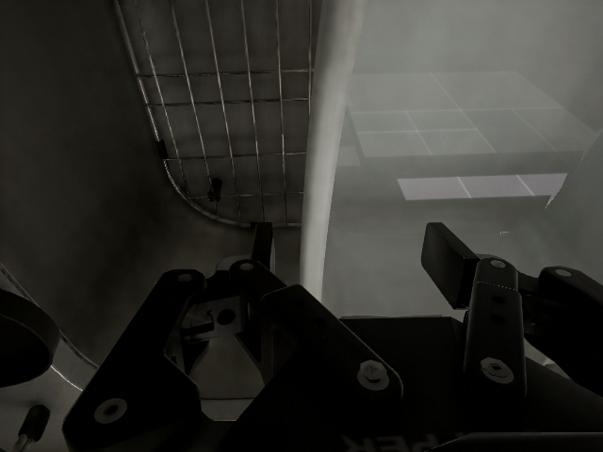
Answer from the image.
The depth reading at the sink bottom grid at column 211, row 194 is 42 cm.
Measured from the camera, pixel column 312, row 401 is 7 cm away.
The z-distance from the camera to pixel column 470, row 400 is 7 cm.
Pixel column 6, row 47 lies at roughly 20 cm from the camera.
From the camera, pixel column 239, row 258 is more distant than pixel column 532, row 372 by 5 cm.
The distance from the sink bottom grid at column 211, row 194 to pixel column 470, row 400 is 38 cm.
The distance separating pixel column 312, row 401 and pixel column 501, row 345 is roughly 4 cm.
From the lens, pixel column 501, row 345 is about 8 cm away.
